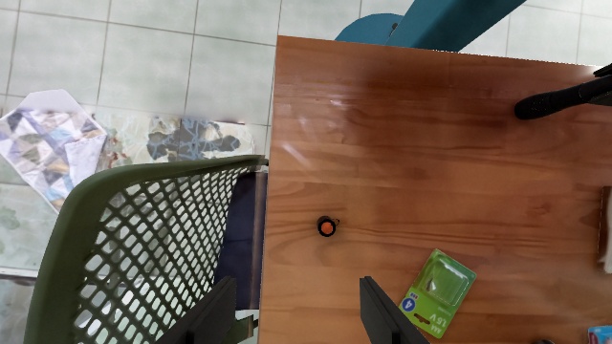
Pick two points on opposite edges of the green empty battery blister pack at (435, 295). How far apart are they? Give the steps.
True span ≈ 11.9 cm
Endpoints: (417, 325), (457, 261)
Span in the image = sqrt((457 - 417)^2 + (325 - 261)^2) = 75 px
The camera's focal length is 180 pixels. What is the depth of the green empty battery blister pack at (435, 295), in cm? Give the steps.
Depth = focal length * true span / span in the image = 180 * 11.9 / 75 = 28.6 cm
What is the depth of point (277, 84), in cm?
28.1
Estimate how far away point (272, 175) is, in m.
0.280
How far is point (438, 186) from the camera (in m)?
0.292
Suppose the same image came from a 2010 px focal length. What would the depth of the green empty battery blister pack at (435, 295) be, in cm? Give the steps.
Depth = focal length * true span / span in the image = 2010 * 11.9 / 75 = 318.9 cm
